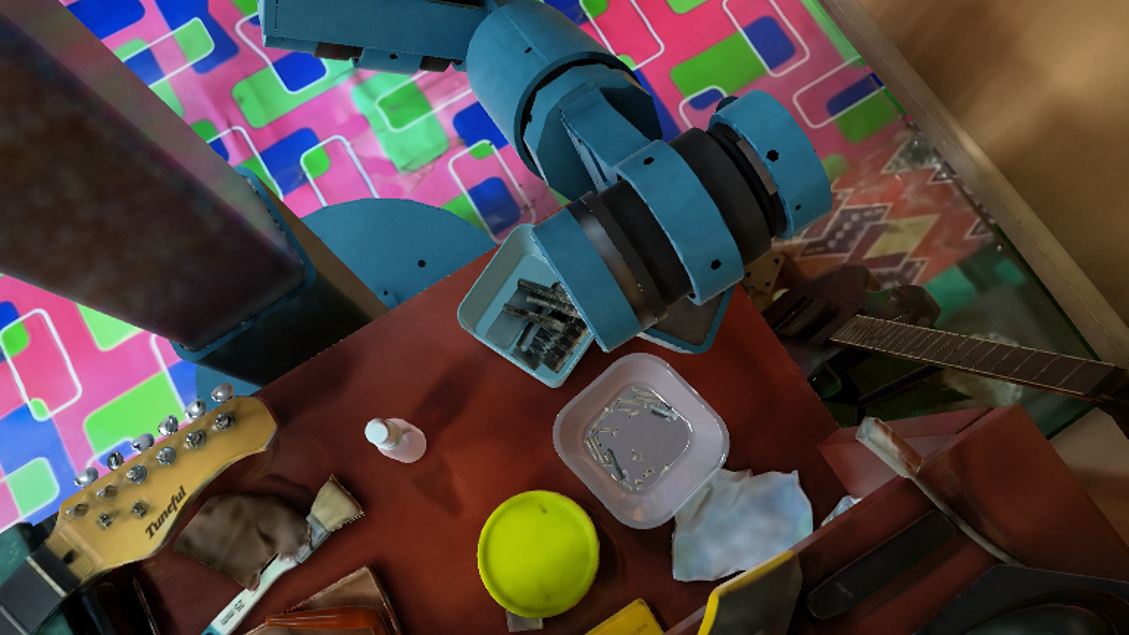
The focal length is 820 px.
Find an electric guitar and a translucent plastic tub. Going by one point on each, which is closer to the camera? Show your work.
Electric guitar: pixel (85, 524), depth ≈ 62.5 cm
Translucent plastic tub: pixel (662, 441), depth ≈ 69.1 cm
Comparison: 62.5 < 69.1
Closer to the camera: electric guitar
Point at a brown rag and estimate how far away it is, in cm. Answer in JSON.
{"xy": [227, 526], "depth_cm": 67.6}
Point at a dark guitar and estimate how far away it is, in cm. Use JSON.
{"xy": [818, 325], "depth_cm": 131.2}
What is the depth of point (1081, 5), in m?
1.223
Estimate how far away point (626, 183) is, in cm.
30.0
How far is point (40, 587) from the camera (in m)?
0.604
